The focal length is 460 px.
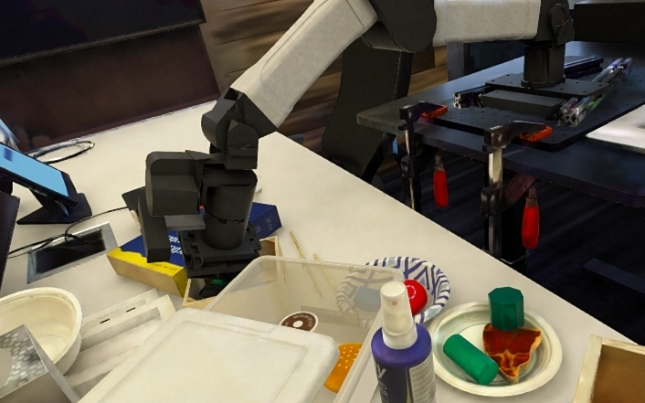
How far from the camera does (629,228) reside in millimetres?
1885

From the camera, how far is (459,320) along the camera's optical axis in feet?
1.803

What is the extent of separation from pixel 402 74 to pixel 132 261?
69.4 centimetres

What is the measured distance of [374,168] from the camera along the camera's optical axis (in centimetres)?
116.2

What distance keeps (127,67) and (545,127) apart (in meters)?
1.622

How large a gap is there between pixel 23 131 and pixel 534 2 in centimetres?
172.7

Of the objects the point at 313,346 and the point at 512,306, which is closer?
the point at 313,346

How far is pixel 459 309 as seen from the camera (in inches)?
21.85

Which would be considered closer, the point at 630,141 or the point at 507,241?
the point at 630,141

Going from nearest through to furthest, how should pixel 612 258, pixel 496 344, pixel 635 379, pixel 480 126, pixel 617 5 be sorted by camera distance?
pixel 635 379, pixel 496 344, pixel 480 126, pixel 617 5, pixel 612 258

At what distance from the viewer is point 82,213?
1141 millimetres

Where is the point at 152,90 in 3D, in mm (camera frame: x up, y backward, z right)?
(415, -1892, -640)

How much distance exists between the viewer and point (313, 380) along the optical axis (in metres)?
0.353

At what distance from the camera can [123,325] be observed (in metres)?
0.666

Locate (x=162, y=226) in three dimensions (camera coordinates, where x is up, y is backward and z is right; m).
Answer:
(-0.033, -0.574, -0.189)

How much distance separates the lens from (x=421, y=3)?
568mm

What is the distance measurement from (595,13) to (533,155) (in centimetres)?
75.5
